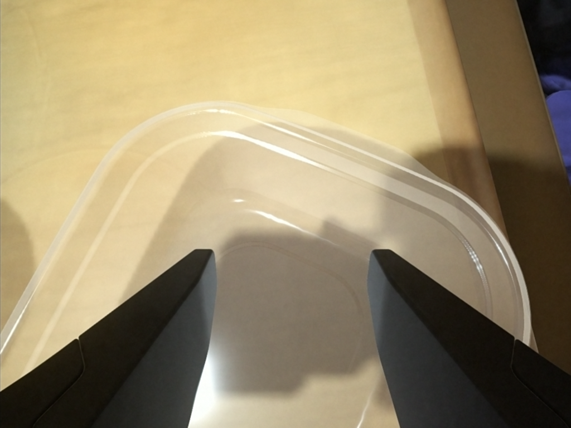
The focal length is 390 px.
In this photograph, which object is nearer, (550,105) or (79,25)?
(79,25)

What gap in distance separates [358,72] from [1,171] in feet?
0.60

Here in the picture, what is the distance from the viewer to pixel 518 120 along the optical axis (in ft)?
0.87

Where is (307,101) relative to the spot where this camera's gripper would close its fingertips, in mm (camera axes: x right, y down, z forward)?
(9, -68, 104)

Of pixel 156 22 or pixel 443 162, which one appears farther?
pixel 156 22

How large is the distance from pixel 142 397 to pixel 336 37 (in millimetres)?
191

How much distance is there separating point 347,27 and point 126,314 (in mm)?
186

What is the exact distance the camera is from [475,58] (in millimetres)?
275

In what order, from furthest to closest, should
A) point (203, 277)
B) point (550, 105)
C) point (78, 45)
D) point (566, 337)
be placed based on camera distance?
point (550, 105), point (566, 337), point (78, 45), point (203, 277)

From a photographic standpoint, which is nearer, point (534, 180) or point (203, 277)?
point (203, 277)

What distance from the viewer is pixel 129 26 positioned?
205 mm

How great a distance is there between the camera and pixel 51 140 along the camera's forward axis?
19.5 centimetres

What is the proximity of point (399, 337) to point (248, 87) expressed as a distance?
0.518ft

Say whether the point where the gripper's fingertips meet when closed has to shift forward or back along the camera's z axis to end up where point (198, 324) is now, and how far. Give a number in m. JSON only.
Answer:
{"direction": "back", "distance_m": 0.017}

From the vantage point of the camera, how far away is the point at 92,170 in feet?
0.63

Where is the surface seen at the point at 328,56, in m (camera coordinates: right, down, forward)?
(0.021, -0.080, 0.196)

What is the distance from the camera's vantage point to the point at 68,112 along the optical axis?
19.8cm

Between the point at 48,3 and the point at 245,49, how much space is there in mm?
113

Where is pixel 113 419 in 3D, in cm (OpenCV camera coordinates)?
(-2.0, 2.3, 4.4)

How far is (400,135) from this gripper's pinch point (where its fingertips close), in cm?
12.2

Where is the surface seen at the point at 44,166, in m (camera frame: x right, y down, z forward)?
(-0.119, -0.023, 0.192)

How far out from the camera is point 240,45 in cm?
20.0

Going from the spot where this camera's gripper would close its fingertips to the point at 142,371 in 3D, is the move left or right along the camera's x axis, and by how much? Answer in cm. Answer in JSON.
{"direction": "left", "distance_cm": 2.0}

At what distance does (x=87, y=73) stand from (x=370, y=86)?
0.14 m

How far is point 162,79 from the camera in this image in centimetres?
19.8

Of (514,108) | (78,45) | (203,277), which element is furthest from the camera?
(514,108)

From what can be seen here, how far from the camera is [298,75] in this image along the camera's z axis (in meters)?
0.20
